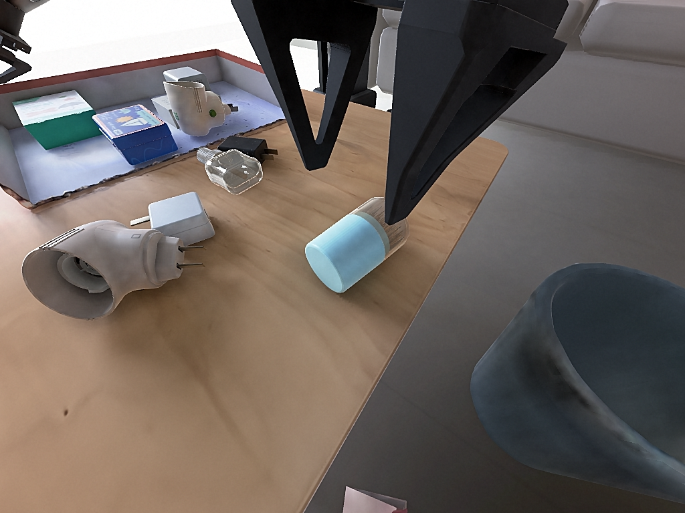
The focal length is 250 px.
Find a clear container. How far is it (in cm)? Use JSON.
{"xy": [327, 259], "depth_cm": 15.2}
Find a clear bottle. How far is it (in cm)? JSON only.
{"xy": [235, 172], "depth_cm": 23.5}
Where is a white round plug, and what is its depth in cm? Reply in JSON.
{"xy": [195, 119], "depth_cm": 30.2}
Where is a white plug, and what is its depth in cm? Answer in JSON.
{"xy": [93, 266], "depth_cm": 13.9}
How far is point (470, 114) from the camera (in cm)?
9.7
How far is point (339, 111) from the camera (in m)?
0.140
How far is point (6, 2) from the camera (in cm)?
42.0
